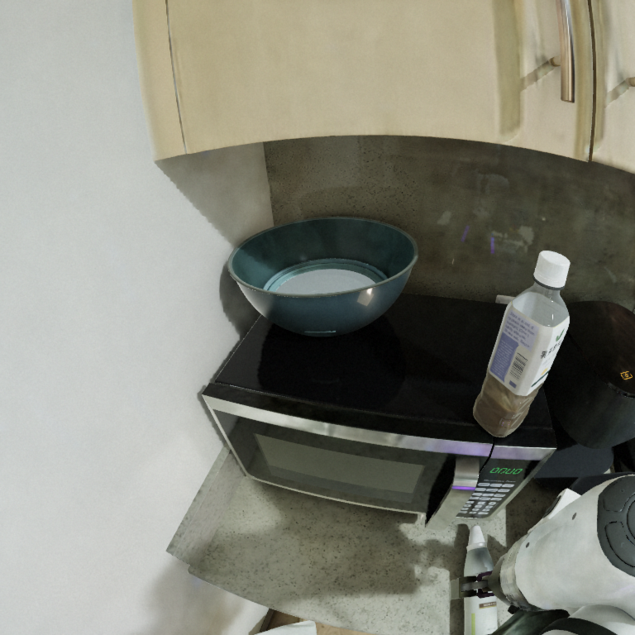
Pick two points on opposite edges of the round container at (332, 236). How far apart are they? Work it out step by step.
Real size ≈ 24.4 cm
Opposite edges: (231, 276), (409, 276)
Apparent size = 409 - 231 = 178 px
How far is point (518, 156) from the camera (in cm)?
43.6
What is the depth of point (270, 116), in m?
0.259
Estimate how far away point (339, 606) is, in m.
0.371
